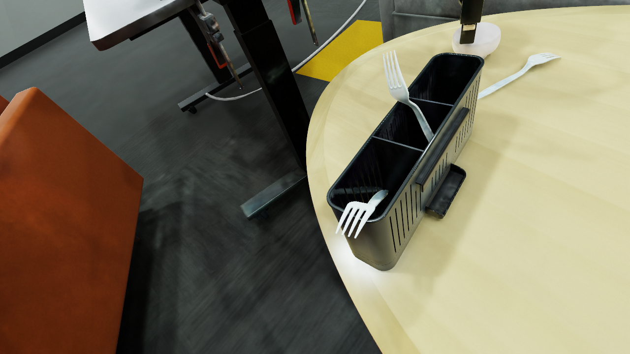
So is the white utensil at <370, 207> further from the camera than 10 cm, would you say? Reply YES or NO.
YES
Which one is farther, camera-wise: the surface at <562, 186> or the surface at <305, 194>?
surface at <305, 194>
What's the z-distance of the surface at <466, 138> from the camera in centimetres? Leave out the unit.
41.8
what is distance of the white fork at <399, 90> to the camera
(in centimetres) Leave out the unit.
33.2
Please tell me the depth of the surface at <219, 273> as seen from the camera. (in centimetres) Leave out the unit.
104.7
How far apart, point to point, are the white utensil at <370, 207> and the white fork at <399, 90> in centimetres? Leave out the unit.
14.2
